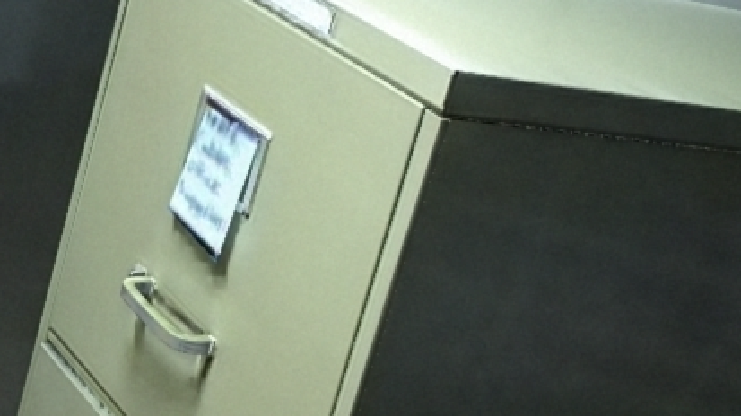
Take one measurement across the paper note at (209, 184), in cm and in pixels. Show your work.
True span ≈ 7.8 cm
Edges: (191, 236), (231, 122)
Apparent span = √((231 − 191)² + (236 − 122)²) = 121 px
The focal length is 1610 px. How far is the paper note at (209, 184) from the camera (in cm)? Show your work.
Depth = focal length × true span / apparent span = 1610 × 7.8 / 121 = 103.8 cm
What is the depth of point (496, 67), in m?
0.884
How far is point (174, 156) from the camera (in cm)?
107.3
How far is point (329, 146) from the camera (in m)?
0.931
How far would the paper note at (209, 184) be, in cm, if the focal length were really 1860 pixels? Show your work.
Depth = focal length × true span / apparent span = 1860 × 7.8 / 121 = 119.9 cm
